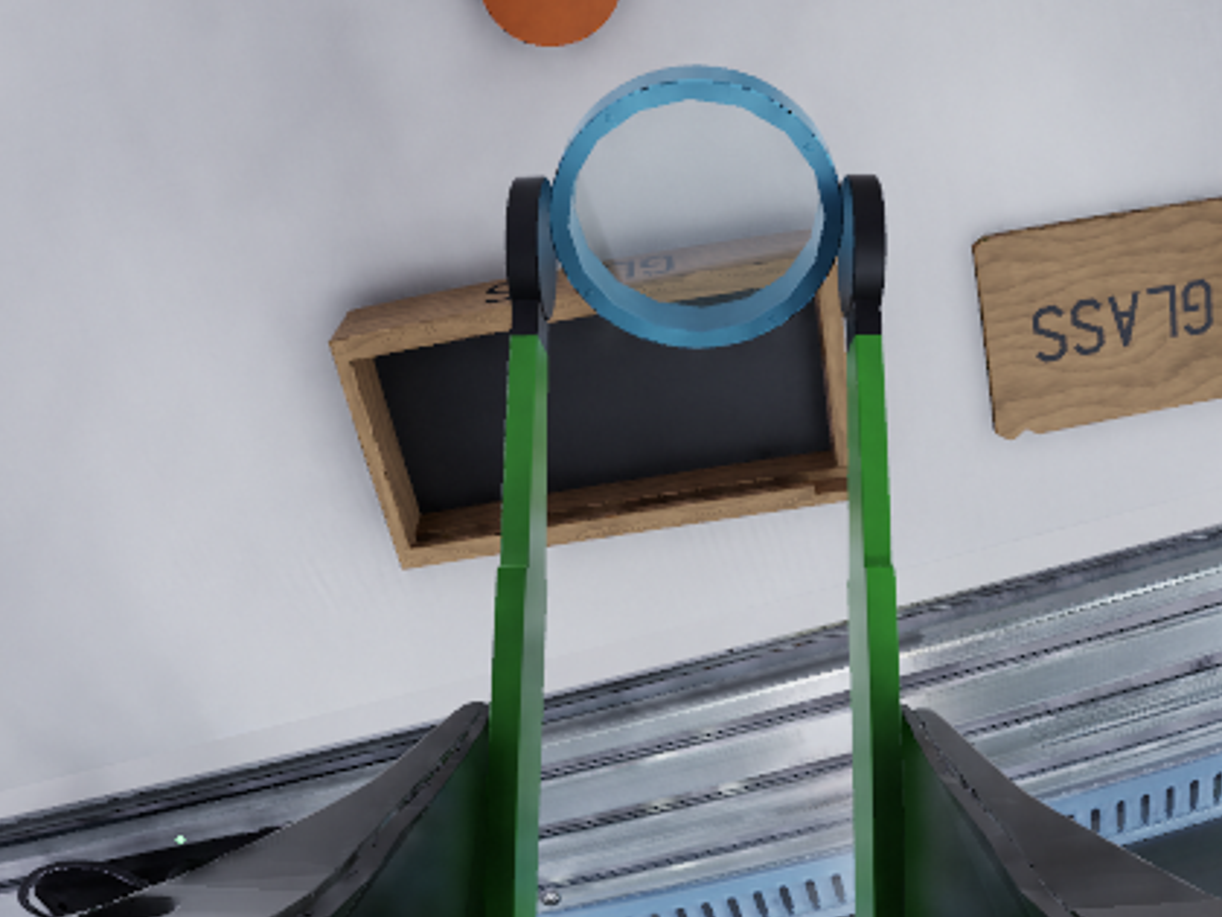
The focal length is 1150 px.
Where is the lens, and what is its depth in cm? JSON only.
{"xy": [696, 167], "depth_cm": 14.5}
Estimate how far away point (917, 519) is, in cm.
36.6
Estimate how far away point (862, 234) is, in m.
0.138
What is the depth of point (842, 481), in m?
0.335
